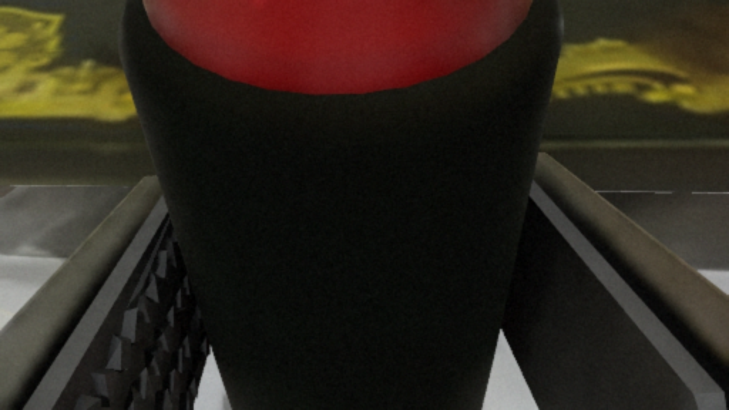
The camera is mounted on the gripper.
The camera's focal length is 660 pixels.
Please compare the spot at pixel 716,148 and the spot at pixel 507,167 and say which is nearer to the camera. spot at pixel 507,167
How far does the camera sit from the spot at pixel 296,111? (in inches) 1.8
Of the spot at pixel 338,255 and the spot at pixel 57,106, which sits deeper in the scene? spot at pixel 57,106
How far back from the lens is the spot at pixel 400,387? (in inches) 2.8
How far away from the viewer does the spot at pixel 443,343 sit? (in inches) 2.7
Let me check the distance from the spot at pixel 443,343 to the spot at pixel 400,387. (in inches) 0.3
